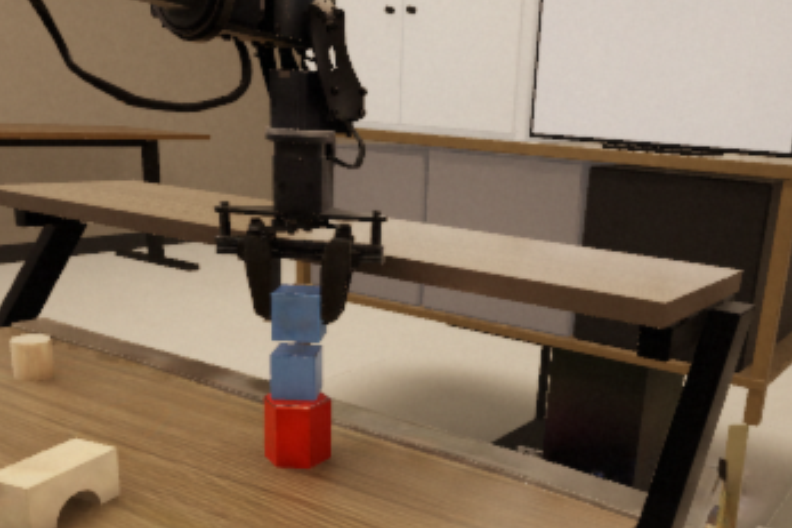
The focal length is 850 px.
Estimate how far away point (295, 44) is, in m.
0.46
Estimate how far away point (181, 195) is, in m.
0.78
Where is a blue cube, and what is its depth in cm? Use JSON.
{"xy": [295, 321], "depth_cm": 51.4}
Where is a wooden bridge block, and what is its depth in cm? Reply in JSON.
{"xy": [87, 472], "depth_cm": 45.8}
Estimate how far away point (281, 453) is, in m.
0.53
